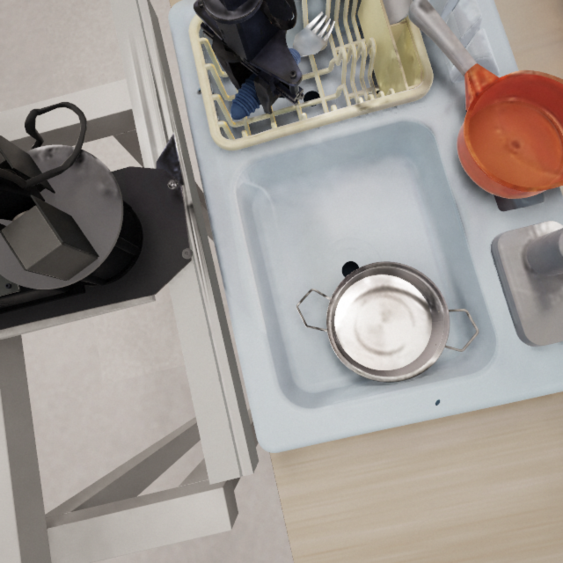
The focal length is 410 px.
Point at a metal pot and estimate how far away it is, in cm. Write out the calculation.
Position in the image: (397, 312)
Endpoints: (345, 278), (433, 364)
Span in pixels = √((433 - 345)² + (364 - 278)²) = 123 px
True span ≈ 9.7 cm
Distance from the camera = focal length · true span / span in pixels = 410 · 9.7 / 123 = 32.3 cm
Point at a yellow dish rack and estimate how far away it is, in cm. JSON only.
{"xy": [408, 75], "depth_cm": 34.6}
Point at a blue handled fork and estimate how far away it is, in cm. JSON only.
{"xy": [306, 43], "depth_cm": 36.8}
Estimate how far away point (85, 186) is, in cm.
31.9
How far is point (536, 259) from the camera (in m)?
0.285
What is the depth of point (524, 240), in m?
0.297
